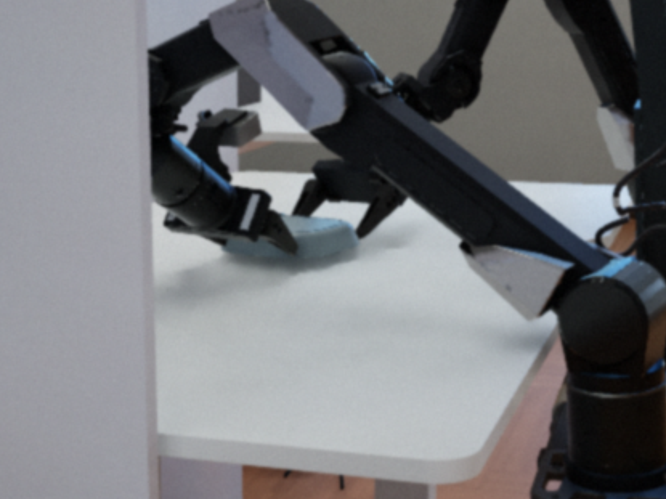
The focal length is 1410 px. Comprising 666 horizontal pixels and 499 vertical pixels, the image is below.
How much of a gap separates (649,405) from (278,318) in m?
0.322

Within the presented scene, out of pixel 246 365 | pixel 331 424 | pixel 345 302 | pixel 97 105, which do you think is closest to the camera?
pixel 97 105

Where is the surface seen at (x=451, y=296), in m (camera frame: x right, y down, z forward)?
(0.110, 0.043, 1.304)

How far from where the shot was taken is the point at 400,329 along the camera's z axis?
3.874 ft

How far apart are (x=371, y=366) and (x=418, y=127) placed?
0.216 metres

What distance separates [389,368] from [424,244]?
1.641ft

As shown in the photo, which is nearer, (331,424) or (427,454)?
(427,454)

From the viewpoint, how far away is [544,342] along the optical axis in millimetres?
1139

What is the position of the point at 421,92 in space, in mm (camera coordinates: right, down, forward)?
(100, -179, 1601)

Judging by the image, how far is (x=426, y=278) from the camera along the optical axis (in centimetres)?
138.0

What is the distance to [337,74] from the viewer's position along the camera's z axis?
45.71 inches

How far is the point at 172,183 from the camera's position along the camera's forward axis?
1.286 metres

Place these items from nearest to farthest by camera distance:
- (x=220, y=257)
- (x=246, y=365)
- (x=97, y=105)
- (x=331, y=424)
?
(x=97, y=105), (x=331, y=424), (x=246, y=365), (x=220, y=257)

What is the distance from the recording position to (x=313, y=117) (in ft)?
3.844

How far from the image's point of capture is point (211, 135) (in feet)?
4.409

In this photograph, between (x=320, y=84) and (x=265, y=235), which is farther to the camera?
(x=265, y=235)

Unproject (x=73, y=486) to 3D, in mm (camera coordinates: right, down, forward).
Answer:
(-170, 155, 917)

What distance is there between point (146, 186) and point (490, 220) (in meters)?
0.352

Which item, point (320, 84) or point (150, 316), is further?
point (320, 84)

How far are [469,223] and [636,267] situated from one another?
0.136 m

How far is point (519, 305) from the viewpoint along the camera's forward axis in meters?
1.122

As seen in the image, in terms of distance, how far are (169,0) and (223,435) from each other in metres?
1.075

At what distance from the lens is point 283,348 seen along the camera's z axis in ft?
3.677
